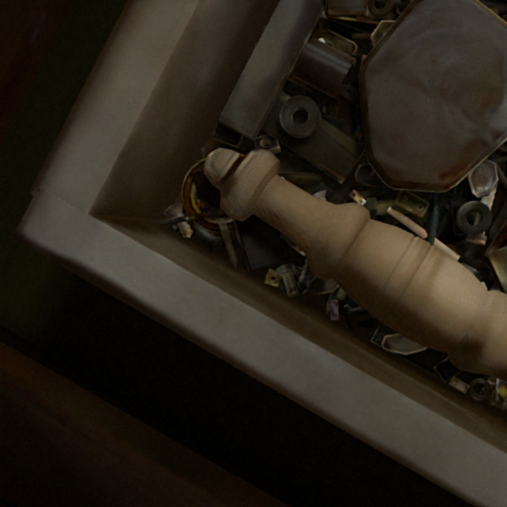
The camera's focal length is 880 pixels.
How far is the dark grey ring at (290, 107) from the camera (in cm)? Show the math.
True span ≈ 1.4 cm
Edge pixels: (285, 101), (314, 131)
Apparent span = √((314 - 285)² + (131 - 101)²) = 42 px
Depth = focal length × true span / apparent span = 880 × 1.4 / 42 = 29.3 cm
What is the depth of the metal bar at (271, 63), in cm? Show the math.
True span ≈ 1.5 cm
Edge pixels: (252, 53), (290, 73)
Apparent span = √((290 - 252)² + (73 - 53)²) = 43 px
Depth = focal length × true span / apparent span = 880 × 1.5 / 43 = 30.7 cm
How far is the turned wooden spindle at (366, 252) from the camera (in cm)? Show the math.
True span ≈ 2.5 cm
Edge pixels: (343, 290), (385, 223)
Apparent span = √((385 - 343)² + (290 - 223)²) = 79 px
Depth = focal length × true span / apparent span = 880 × 2.5 / 79 = 27.8 cm
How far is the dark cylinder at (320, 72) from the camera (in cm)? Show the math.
True span ≈ 1.5 cm
Edge pixels: (313, 87), (334, 48)
Apparent span = √((334 - 313)² + (87 - 48)²) = 44 px
Depth = focal length × true span / apparent span = 880 × 1.5 / 44 = 30.0 cm
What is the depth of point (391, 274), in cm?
27.2
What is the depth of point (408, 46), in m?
0.289
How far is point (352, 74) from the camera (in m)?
0.306
